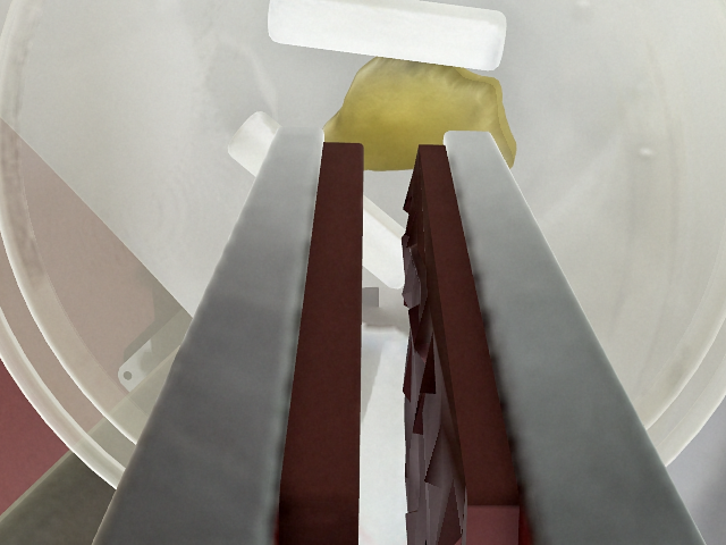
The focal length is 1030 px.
Q: Depth reading at the point at (436, 21)? I need it in millimetres. Number only.
A: 166
Q: Where along the depth axis is the point at (365, 529), counting from the camera? I need it in millimetres. Number only.
A: 82
Q: What's the straight distance from the point at (461, 410) over to the point at (391, 544)? I need it in millimetres. Number only.
A: 42
Q: Which sits closer to the camera, the point at (391, 544) or the point at (70, 458), in this frame?
A: point at (391, 544)
